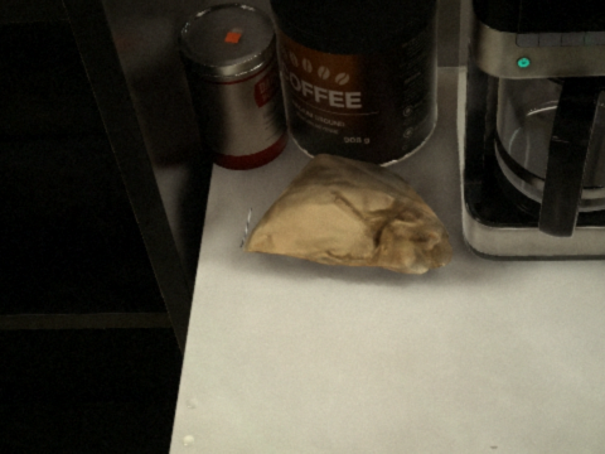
Q: What's the distance from my viewpoint to the spot at pixel (395, 236)? Report lengths in millimeters. Number only.
A: 962
Q: The spot at pixel (38, 165) and the silver coffee tin located at (232, 139): which of them is farther from the lens?
A: spot at pixel (38, 165)
Q: How far into the scene is the coffee can located at (358, 117), counting from the camera? Report lengths in millimeters. Number only.
A: 1019
